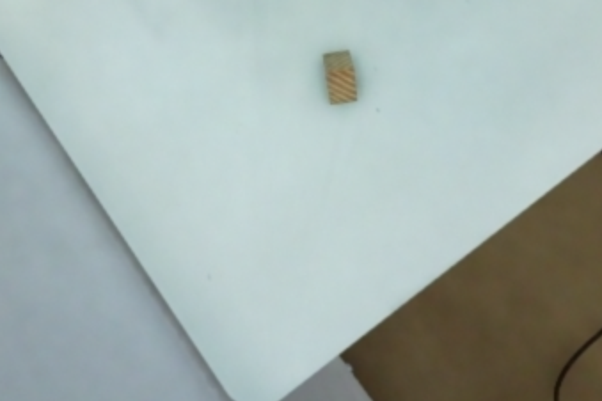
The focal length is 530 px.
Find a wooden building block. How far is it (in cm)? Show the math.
Pixel: (343, 75)
Edge pixels: (336, 51), (344, 102)
Apparent size = √((344 − 336)² + (102 − 51)²) = 52 px
Physical size ≈ 4.6 cm
Depth = focal length × physical size ÷ apparent size = 530 × 4.6 ÷ 52 = 46.9 cm
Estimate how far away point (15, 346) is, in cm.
26.2
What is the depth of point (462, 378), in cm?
111.1
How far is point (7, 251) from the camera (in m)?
0.311
